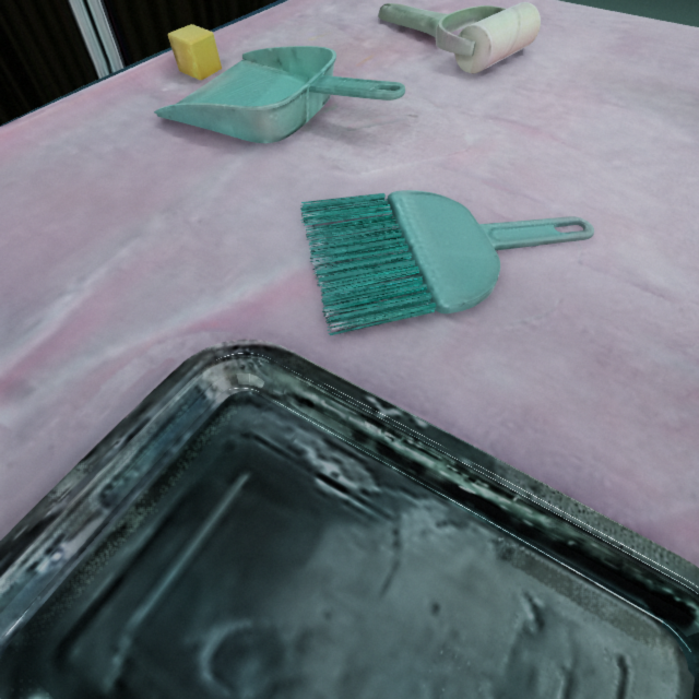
Q1. I'd like to know the distance between the green dustpan @ (272, 81) and the yellow cube @ (192, 52).
A1. It comes to 0.078 m.

Q2. I'd like to know the distance between the surface at (258, 346) and the green brush @ (438, 227).
A2. It comes to 0.156 m.

Q3. I'd like to know the distance between the surface at (185, 647) and the surface at (191, 378).
A3. It comes to 0.108 m.

